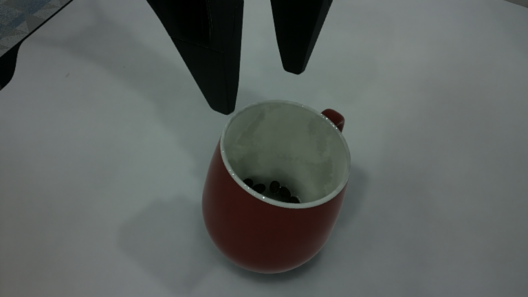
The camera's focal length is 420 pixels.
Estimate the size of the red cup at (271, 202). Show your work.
Actual size ≈ 11.1 cm
Edges: (258, 272), (292, 101)
Size in the image = √((292 - 258)² + (272 - 101)²) = 174 px
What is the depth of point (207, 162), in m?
0.347
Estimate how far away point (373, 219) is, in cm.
33.9
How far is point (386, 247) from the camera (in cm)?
32.5
